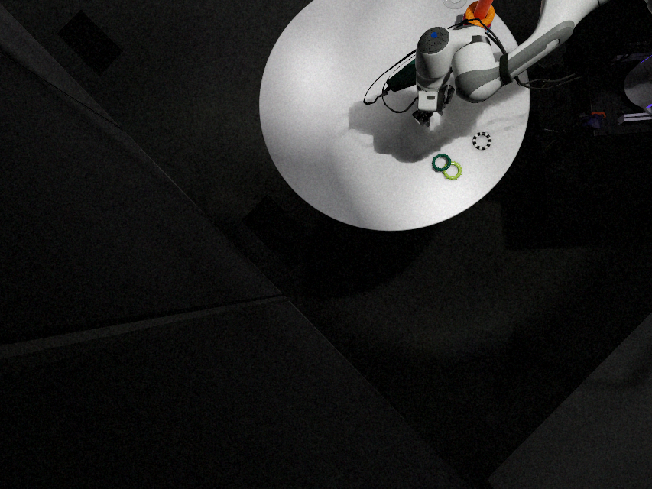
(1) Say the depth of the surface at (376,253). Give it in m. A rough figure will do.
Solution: 2.4m
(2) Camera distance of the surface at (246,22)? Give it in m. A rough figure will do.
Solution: 2.6m
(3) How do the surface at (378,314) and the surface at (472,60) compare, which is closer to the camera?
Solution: the surface at (472,60)
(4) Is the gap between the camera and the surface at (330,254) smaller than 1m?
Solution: no
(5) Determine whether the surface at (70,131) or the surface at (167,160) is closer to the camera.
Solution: the surface at (70,131)
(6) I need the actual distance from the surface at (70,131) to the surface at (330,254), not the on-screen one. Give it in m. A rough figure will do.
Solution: 1.4m
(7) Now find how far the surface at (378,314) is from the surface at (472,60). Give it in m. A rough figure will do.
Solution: 1.7m
